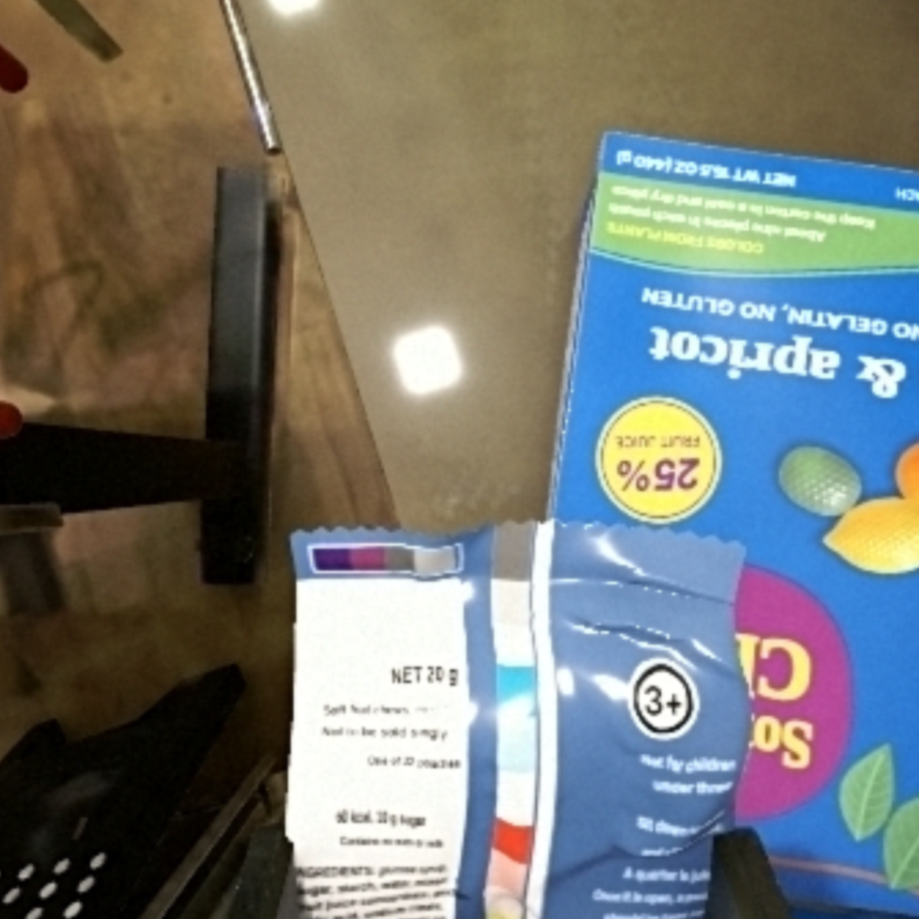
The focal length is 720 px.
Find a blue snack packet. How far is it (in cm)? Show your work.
Pixel: (539, 678)
Edge pixels: (293, 732), (751, 732)
Size in pixels = 751 − 293 = 458 px
Physical size ≈ 6.6 cm
Depth = focal length × physical size / size in pixels = 720 × 6.6 / 458 = 10.4 cm
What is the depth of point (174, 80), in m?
1.249
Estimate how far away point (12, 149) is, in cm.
124.1
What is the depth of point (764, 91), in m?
0.284
